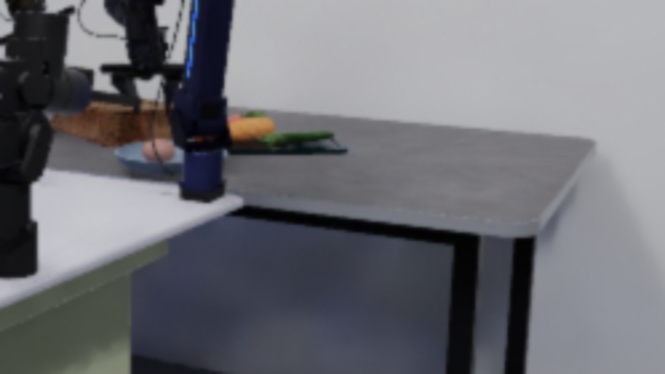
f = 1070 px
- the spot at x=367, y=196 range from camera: 5.6 feet
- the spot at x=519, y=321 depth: 7.5 feet
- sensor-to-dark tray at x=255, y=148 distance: 6.6 feet
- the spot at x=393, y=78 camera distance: 7.8 feet
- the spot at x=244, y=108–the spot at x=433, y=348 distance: 2.3 feet
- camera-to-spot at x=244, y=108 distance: 8.2 feet
